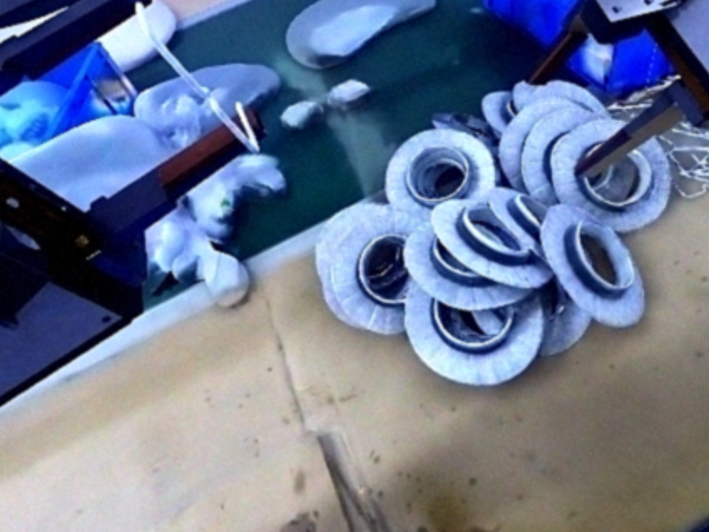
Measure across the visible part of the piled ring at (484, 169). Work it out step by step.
Physical size ≈ 12.6 cm
Opposite edges: (385, 187), (493, 156)
Size in pixels = √((493 − 385)² + (187 − 156)²) = 112 px
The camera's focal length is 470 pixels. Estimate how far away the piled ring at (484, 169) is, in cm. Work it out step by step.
Depth = focal length × physical size ÷ size in pixels = 470 × 12.6 ÷ 112 = 52.9 cm
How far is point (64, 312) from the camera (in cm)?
19.4
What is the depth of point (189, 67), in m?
0.98
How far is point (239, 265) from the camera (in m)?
0.57
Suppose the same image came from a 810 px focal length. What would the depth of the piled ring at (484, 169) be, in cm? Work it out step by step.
Depth = focal length × physical size ÷ size in pixels = 810 × 12.6 ÷ 112 = 91.1 cm
